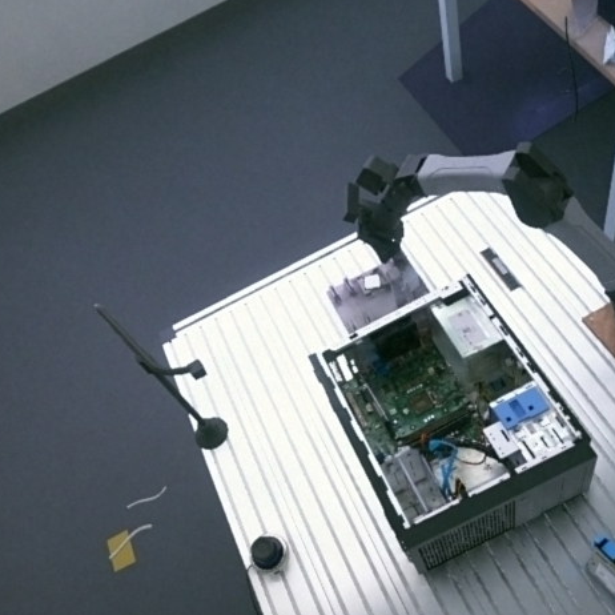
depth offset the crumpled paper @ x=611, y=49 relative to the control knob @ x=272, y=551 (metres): 0.6
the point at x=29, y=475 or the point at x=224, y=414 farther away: point at x=29, y=475
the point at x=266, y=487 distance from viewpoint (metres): 1.4
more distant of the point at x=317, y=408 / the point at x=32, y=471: point at x=32, y=471
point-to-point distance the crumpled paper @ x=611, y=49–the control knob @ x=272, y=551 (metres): 1.5
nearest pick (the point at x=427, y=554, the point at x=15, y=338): point at x=427, y=554
